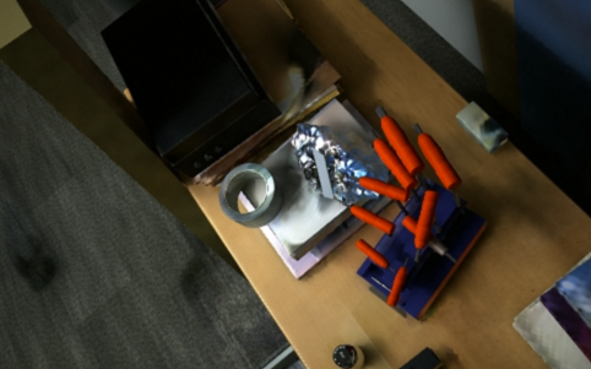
Which object has the greater depth, the black box at (206, 96) or the hex key at (404, 174)?

The black box.

Judging from the image, how far is the grey tape roll at (275, 195) from the black bracket at (427, 357)? Answer in inches.

13.8 inches.

Tell me the distance between the camera and the grey tape roll at (275, 195). Answer in inches.

39.9 inches.

Along the viewing direction, how far away is point (509, 98)? Answer in inches.

74.8 inches.

What's the spatial distance between the hex key at (404, 174) and the black box at (206, 96)? Answer in inches.

15.2 inches.

If I'm looking through this camera, how far away is the weight at (351, 354)? Answer in inches.

37.0 inches.

How far is point (136, 7) from where the picture was taken? Answer in inches.

45.6 inches.

How much depth separates point (109, 47) from point (207, 293)? Answer in inches.

40.7 inches.

